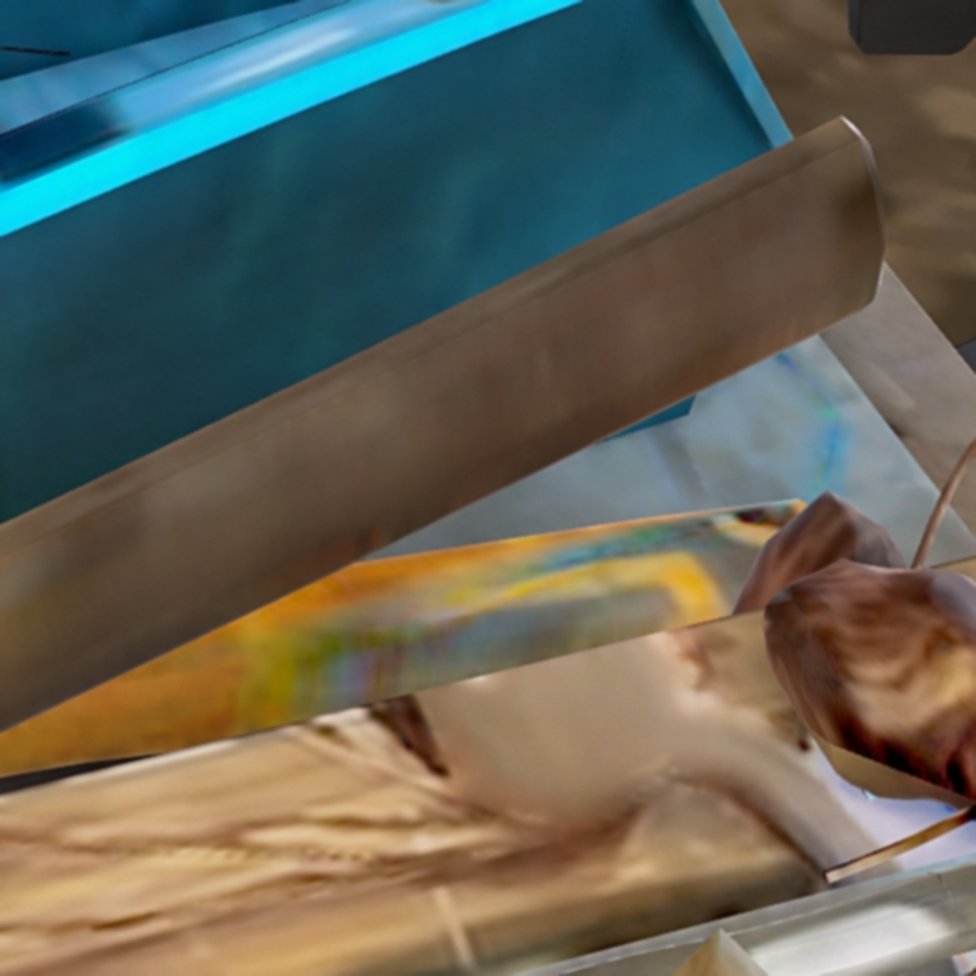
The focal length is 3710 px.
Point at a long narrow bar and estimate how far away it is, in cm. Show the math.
Position in the image: (757, 272)
Edge pixels: (387, 340), (468, 506)
Apparent span = sqrt((468 - 387)**2 + (506 - 340)**2) = 185 px
True span ~ 2.4 cm
Distance from the camera = focal length * true span / apparent span = 3710 * 2.4 / 185 = 48.1 cm
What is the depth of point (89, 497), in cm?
45.8
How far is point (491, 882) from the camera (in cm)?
41.4
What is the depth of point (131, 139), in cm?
48.2
